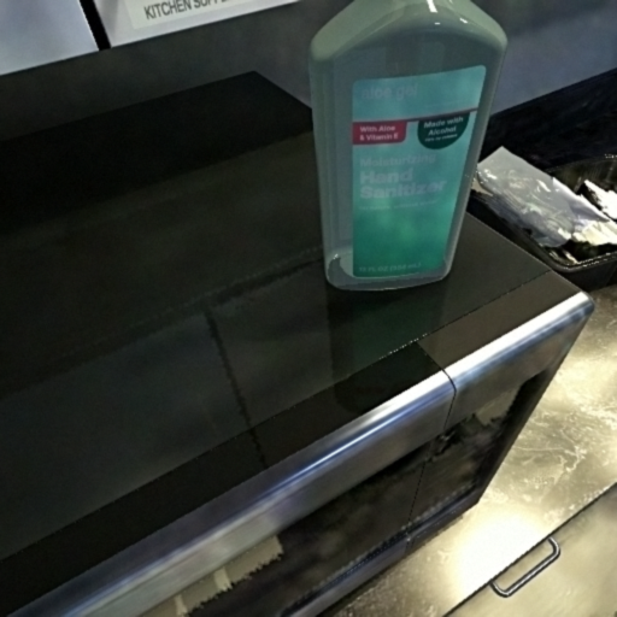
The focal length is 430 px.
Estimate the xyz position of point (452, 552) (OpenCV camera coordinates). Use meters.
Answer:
(0.153, 0.260, 0.455)

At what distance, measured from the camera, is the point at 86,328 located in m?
0.248

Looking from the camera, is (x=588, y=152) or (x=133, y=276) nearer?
(x=133, y=276)

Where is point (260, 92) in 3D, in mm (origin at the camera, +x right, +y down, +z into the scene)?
(-52, -237, 468)

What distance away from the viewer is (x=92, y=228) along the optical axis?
1.041 feet

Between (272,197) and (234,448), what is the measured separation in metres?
0.199

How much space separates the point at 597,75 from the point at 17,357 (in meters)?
1.251

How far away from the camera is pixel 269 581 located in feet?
0.904

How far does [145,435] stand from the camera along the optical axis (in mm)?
198

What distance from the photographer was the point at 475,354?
0.699 feet

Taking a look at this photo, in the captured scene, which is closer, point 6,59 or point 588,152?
point 6,59

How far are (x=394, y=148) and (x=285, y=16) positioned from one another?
0.529 m

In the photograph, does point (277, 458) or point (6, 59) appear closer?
point (277, 458)

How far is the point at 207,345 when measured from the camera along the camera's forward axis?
0.760 ft

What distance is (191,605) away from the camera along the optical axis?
0.756ft

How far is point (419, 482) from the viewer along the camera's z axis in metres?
0.306

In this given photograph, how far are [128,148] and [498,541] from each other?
55.0 cm
